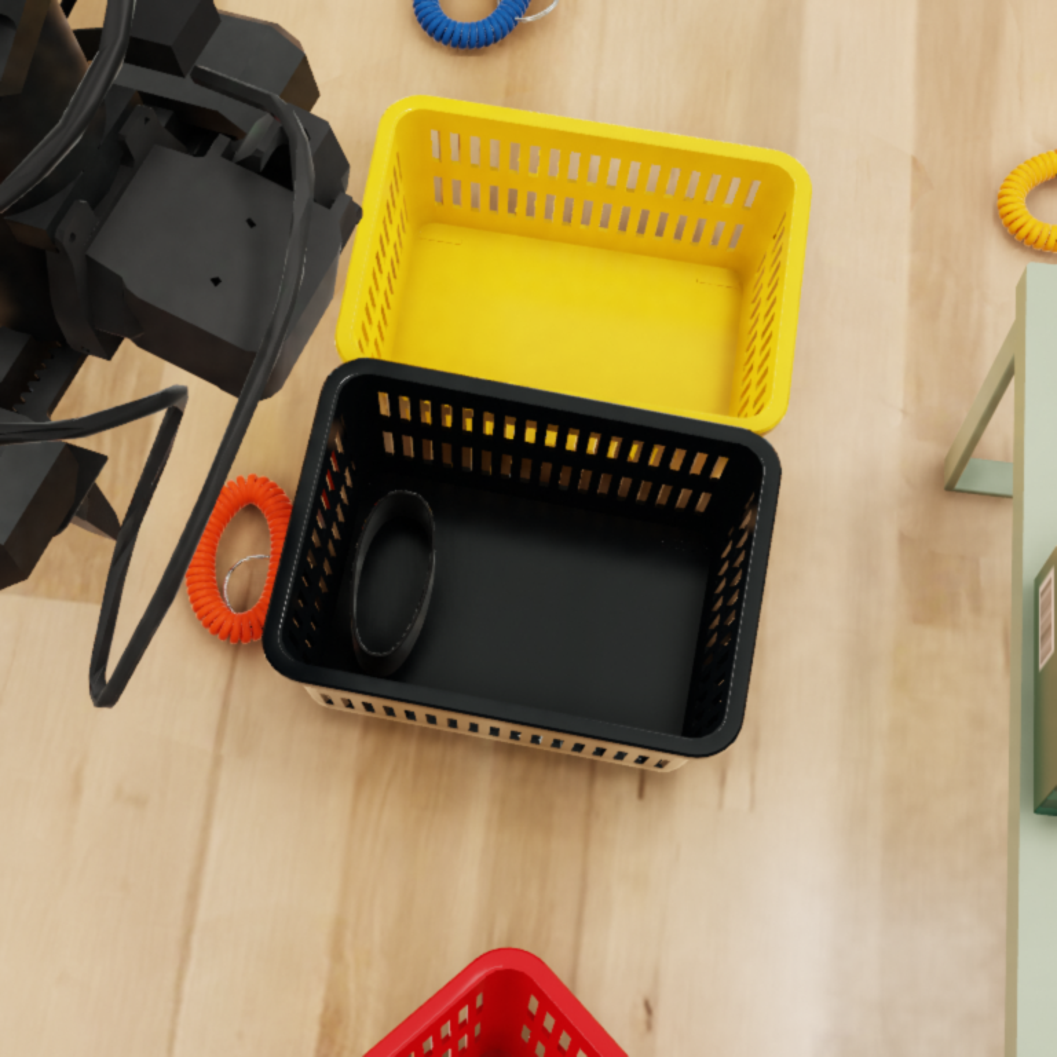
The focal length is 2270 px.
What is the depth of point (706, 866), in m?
0.749
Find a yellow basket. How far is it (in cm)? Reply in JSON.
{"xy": [664, 307], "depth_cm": 83.4}
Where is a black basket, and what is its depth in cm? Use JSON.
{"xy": [633, 621], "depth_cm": 77.9}
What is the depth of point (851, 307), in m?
0.842
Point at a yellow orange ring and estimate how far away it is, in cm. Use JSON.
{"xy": [1046, 165], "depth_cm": 86.2}
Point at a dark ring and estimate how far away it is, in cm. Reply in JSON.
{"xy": [405, 501], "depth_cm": 77.7}
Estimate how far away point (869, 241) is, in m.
0.855
